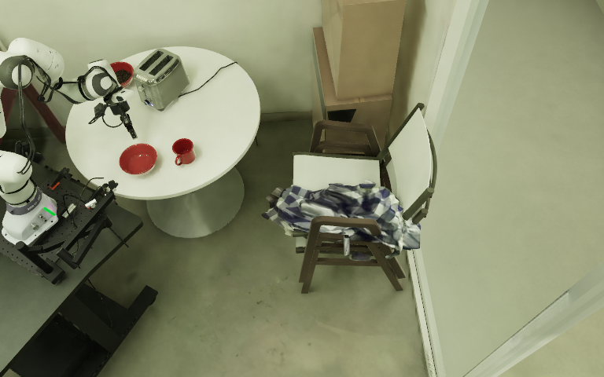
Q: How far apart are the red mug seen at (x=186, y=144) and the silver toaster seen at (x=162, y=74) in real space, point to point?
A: Approx. 1.1 feet.
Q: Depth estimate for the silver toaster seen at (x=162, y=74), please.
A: Approx. 7.3 feet.
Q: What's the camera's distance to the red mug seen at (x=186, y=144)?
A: Approx. 7.2 feet.
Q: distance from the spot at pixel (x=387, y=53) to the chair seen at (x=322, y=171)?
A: Approx. 2.0 feet.
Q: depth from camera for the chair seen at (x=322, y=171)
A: Approx. 7.7 feet.
